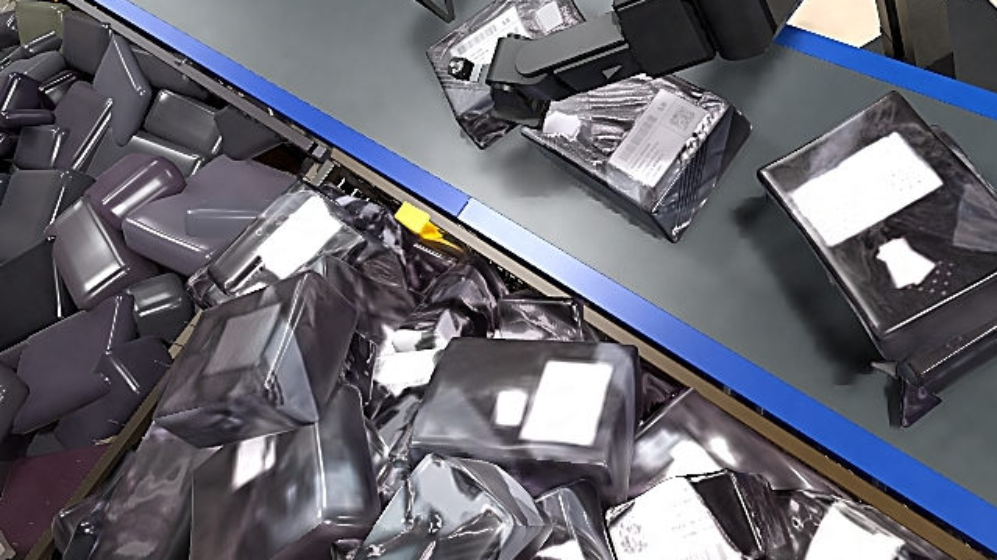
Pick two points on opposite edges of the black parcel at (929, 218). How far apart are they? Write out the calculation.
Actual span ~ 30.9 cm
Opposite edges: (862, 109), (990, 319)
Apparent span = sqrt((990 - 862)**2 + (319 - 109)**2) = 246 px
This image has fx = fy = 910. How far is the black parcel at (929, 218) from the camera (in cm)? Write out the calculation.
Distance = focal length * actual span / apparent span = 910 * 30.9 / 246 = 114.3 cm
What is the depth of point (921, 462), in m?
1.206
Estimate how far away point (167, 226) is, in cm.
206.8
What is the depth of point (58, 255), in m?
2.101
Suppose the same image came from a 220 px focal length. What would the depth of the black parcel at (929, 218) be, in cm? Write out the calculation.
Distance = focal length * actual span / apparent span = 220 * 30.9 / 246 = 27.6 cm
